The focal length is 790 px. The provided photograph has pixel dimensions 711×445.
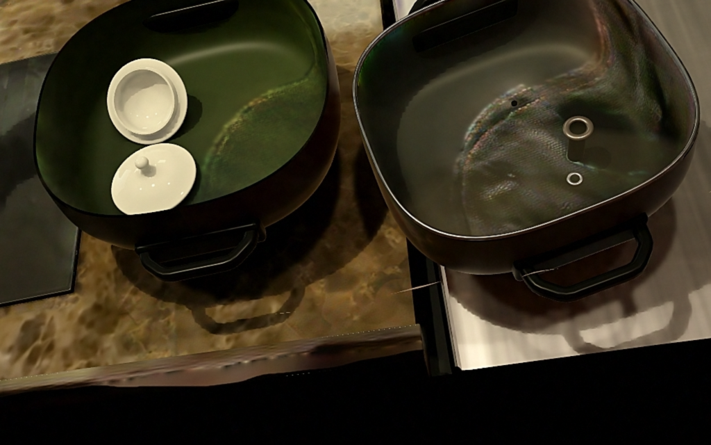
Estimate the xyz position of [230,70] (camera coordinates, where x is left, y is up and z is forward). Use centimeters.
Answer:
(15.0, 18.2, 95.0)

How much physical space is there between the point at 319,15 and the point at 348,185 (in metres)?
0.282

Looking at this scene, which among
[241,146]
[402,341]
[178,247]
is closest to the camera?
[402,341]

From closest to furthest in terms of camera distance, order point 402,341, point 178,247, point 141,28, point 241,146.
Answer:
1. point 402,341
2. point 178,247
3. point 241,146
4. point 141,28

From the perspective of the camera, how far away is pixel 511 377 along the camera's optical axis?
2.721ft

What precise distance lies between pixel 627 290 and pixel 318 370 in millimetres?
316

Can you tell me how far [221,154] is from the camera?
883 mm

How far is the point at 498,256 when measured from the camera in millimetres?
700

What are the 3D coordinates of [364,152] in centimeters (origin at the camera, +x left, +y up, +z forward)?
(-1.1, 8.1, 91.8)

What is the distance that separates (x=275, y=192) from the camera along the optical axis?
75.8 centimetres

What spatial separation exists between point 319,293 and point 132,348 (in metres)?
0.207

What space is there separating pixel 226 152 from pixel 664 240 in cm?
47.3

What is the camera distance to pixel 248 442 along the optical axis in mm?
962

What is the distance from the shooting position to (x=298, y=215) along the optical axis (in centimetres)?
89.0

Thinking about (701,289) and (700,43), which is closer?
(701,289)

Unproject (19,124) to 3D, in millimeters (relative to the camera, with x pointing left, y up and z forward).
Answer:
(444, 130, 1049)

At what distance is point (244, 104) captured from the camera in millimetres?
916

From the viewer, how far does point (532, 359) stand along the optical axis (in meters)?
0.769

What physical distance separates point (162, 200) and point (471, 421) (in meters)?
0.441

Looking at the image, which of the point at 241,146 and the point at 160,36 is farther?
the point at 160,36

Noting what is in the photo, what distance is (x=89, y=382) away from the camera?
76.8cm

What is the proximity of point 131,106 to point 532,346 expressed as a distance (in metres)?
0.523

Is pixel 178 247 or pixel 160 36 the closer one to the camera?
pixel 178 247
